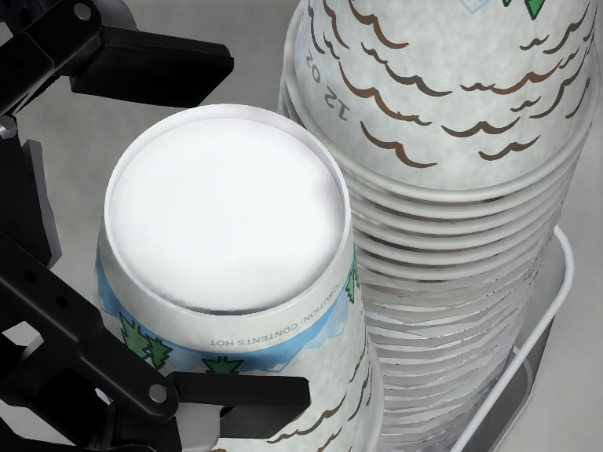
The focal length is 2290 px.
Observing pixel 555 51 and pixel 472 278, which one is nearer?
pixel 555 51

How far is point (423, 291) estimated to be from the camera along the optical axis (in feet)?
2.218

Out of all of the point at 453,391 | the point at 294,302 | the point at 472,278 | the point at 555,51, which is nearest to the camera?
the point at 294,302

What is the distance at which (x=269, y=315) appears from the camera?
21.12 inches

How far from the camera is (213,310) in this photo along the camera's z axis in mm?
542

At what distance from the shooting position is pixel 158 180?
0.558 metres

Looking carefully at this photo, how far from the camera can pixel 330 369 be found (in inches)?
22.84

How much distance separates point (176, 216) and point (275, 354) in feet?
0.135

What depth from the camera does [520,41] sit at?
0.577 metres

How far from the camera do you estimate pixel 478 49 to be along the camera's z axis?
57.7 centimetres

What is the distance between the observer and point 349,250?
0.554 metres

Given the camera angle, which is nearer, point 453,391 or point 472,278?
point 472,278

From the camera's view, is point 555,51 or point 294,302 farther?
point 555,51

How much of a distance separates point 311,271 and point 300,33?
0.358 ft

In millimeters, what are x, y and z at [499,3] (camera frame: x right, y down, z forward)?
(49, -55, 562)

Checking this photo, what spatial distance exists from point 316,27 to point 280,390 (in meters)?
0.125

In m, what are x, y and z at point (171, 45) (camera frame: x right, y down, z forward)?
(-0.032, -0.044, 0.562)

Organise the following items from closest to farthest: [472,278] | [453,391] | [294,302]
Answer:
[294,302] → [472,278] → [453,391]

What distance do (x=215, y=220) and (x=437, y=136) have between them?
8.2 cm

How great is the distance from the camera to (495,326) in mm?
723

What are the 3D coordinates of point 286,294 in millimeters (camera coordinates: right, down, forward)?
(-3, 16, 545)

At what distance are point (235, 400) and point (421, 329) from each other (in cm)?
18.7
